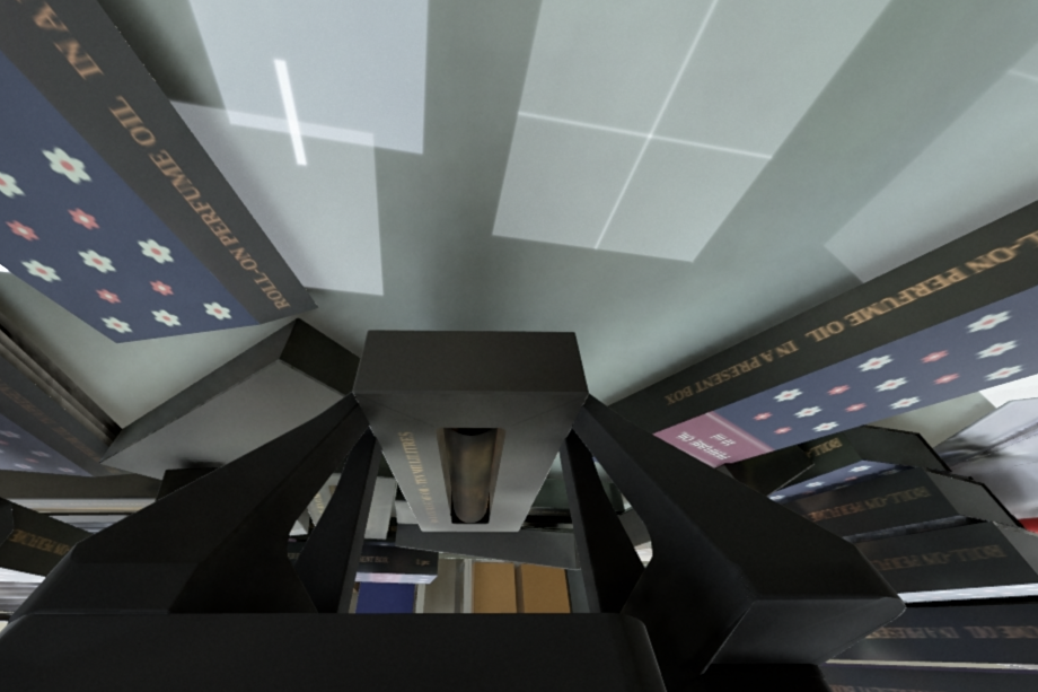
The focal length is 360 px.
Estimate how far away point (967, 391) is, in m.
0.13
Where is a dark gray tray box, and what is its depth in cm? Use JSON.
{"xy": [473, 379], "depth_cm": 8.9}
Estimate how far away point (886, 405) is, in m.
0.13
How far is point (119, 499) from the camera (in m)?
0.23
